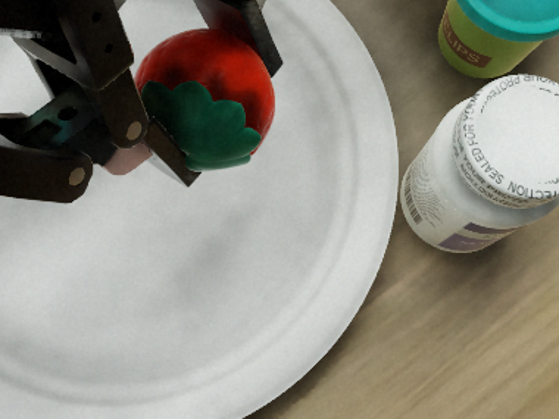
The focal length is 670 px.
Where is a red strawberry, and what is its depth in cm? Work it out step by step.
Location: (224, 97)
Edge pixels: (168, 38), (254, 153)
Apparent span = √((254 - 168)² + (153 - 38)²) = 144 px
Real span ≈ 4.3 cm
Distance from the camera = focal length · real span / apparent span = 670 · 4.3 / 144 = 20.0 cm
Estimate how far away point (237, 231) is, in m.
0.275
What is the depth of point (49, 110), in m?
0.172
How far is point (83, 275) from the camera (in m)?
0.272
